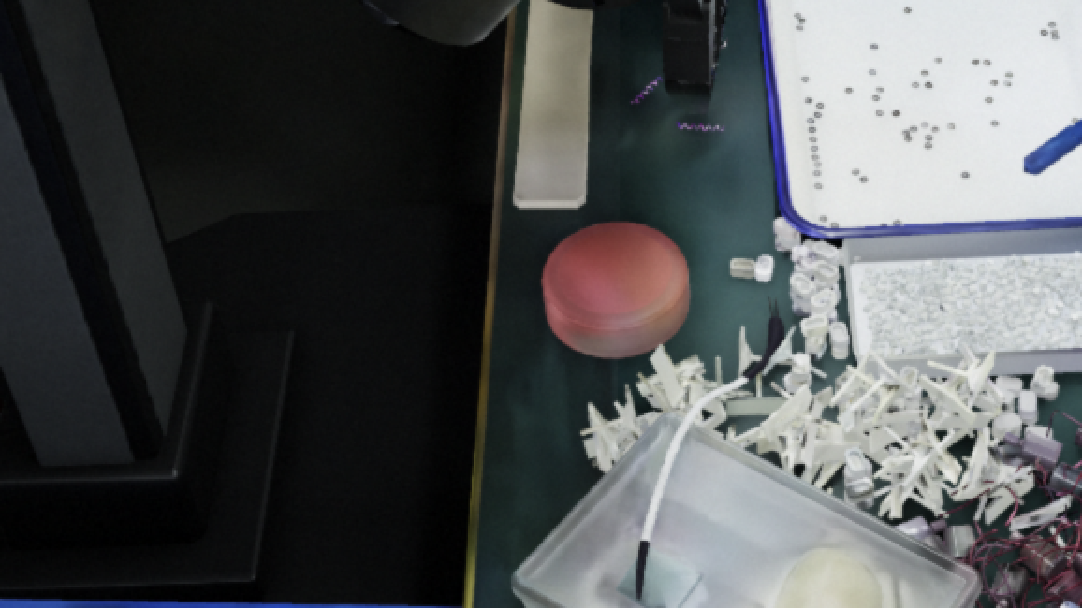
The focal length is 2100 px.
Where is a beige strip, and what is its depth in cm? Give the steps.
Pixel: (558, 94)
Edges: (522, 98), (589, 103)
Size in the image = sqrt((589 - 522)**2 + (103 - 98)**2) = 67 px
Actual size ~ 4.1 cm
Depth = focal length * actual size / size in the image = 2100 * 4.1 / 67 = 128.5 cm
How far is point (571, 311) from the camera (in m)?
1.12
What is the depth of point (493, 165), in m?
2.33
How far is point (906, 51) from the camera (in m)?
1.30
